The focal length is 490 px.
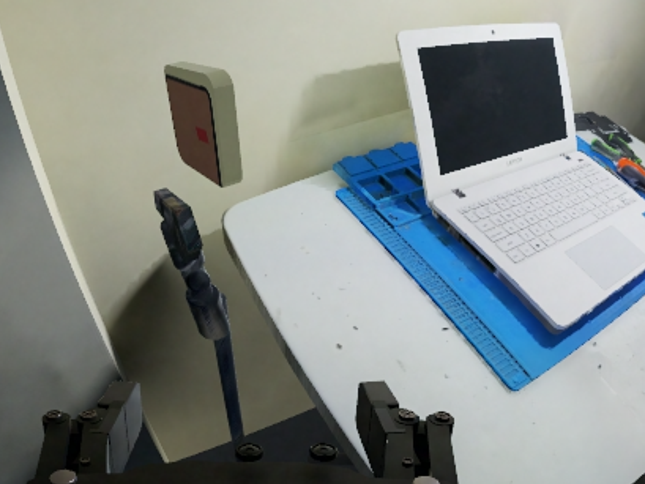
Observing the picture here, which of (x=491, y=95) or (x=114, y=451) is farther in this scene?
(x=491, y=95)

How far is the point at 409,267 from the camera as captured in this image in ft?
1.583

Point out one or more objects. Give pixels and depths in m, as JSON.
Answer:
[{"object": "white keyboard top case", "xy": [571, 224], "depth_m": 0.517}, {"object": "white laptop", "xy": [497, 84], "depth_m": 0.559}]

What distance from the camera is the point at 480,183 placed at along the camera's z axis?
0.568 meters

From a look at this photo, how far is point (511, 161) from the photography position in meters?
0.588

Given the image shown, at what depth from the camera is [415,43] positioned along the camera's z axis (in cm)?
49.6

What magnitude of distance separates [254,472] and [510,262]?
1.387 feet

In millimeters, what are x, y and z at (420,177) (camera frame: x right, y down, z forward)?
(119, -78, 588)

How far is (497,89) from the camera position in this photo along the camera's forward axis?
560 mm

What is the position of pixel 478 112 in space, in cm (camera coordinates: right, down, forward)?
(18.6, -15.2, 55.0)

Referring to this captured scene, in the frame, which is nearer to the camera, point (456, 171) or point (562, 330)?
point (562, 330)

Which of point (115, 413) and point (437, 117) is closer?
point (115, 413)

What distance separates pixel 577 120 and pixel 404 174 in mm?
412

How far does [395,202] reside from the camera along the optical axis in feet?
1.821

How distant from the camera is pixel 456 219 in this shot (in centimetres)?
50.9

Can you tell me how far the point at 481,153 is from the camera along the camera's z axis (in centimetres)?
56.2

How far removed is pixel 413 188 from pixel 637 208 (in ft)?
1.002

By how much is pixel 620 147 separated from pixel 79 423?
0.843m
